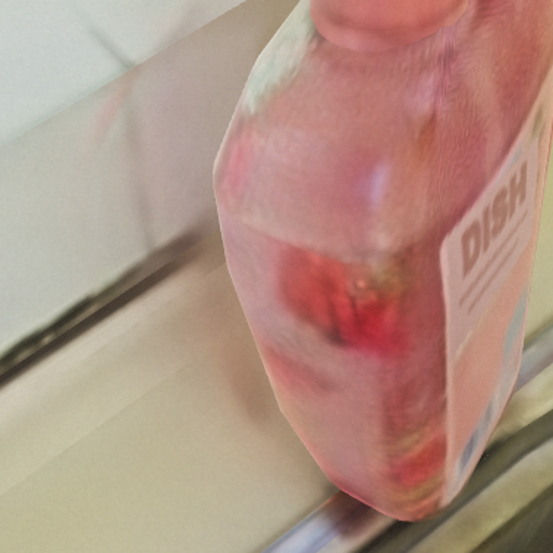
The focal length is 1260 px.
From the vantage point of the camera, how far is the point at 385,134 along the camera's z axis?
10.88 inches

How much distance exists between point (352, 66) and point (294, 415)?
0.130 meters

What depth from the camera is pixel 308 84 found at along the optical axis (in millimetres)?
282

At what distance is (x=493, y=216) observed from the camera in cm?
32.2

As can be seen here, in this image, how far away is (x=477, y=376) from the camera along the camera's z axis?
37.6 centimetres

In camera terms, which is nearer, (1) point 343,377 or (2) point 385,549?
(1) point 343,377

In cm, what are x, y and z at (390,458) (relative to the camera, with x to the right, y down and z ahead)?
(3.3, 5.3, 36.4)

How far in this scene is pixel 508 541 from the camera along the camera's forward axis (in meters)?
0.453

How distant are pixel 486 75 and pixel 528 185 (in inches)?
2.46

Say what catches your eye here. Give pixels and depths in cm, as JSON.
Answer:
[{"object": "pink soap pump bottle", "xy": [349, 324], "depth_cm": 30.6}]

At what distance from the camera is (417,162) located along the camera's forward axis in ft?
0.913

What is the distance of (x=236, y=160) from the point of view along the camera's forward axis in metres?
0.294

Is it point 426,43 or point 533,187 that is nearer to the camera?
point 426,43

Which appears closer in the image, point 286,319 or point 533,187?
point 286,319

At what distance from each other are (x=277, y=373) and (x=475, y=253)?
0.069 m

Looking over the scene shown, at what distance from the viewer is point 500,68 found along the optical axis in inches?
11.56

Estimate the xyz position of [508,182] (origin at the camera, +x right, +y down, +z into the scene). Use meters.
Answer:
(0.060, -0.024, 0.323)
